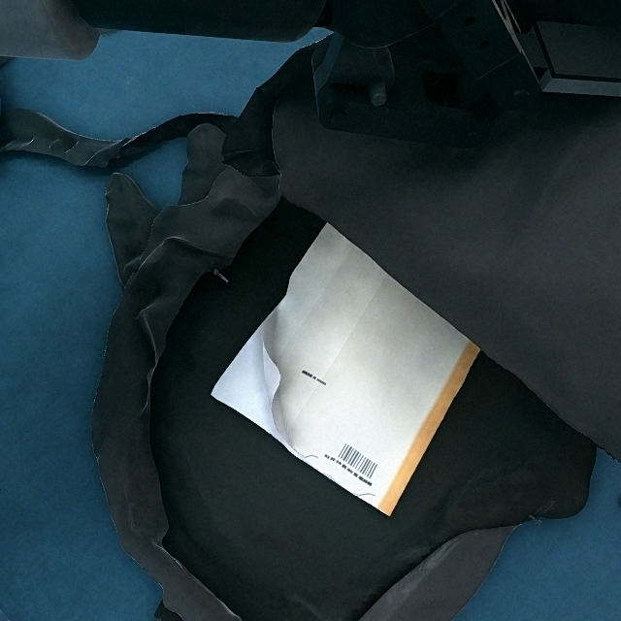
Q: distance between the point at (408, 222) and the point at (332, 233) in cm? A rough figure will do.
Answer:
17 centimetres
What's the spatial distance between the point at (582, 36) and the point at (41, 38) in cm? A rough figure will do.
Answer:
15 centimetres
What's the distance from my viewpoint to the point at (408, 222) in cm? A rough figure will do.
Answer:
21 centimetres
